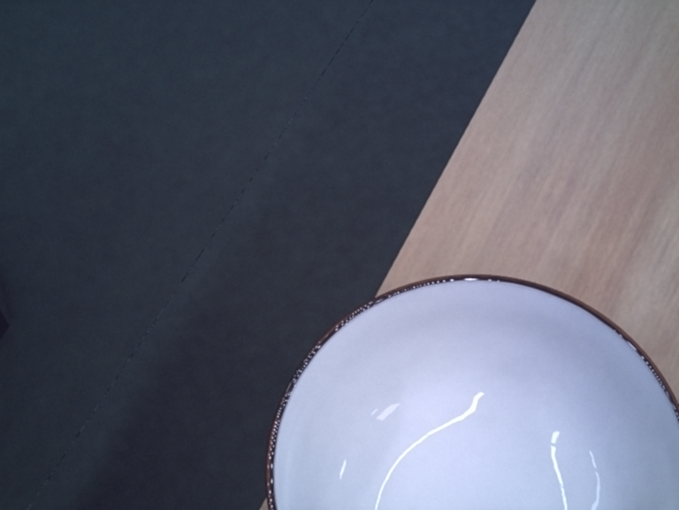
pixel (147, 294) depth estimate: 1.27 m.
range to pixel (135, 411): 1.23 m.
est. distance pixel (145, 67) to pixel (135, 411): 0.34 m.
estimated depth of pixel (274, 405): 1.23 m.
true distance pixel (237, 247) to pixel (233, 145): 0.10 m.
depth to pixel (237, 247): 1.29 m.
